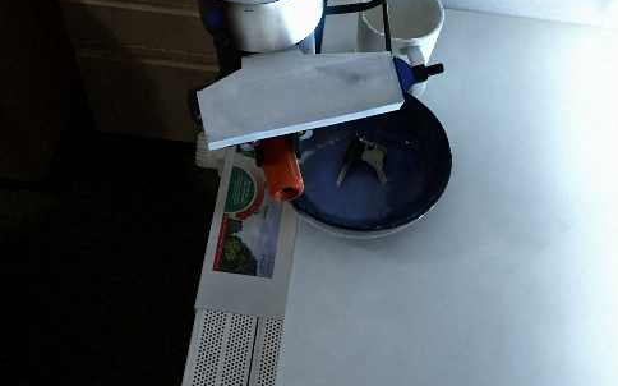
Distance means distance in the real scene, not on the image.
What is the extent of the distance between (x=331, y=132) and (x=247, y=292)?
232 mm

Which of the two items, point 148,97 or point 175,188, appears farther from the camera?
point 175,188

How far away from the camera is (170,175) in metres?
1.74

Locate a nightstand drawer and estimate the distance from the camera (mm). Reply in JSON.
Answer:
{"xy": [118, 10], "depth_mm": 1344}

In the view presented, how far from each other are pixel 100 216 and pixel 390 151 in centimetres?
100.3

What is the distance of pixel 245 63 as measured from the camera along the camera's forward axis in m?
0.51

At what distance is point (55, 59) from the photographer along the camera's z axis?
5.192 feet

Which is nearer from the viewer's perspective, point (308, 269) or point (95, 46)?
point (308, 269)

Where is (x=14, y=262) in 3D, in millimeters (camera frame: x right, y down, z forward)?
(-622, 147, 1600)

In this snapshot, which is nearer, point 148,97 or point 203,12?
point 203,12

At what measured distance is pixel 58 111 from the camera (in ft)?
5.39

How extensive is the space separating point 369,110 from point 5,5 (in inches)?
40.13

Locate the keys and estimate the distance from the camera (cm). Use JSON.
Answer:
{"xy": [372, 151], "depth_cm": 81.8}

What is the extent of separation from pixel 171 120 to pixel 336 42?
75.0cm

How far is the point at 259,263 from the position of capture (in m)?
0.95

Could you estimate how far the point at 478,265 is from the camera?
78.7 centimetres

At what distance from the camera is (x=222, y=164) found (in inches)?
41.31

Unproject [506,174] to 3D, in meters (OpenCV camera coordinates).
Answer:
(0.217, -0.020, 0.849)

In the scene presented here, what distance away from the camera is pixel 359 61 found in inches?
19.88
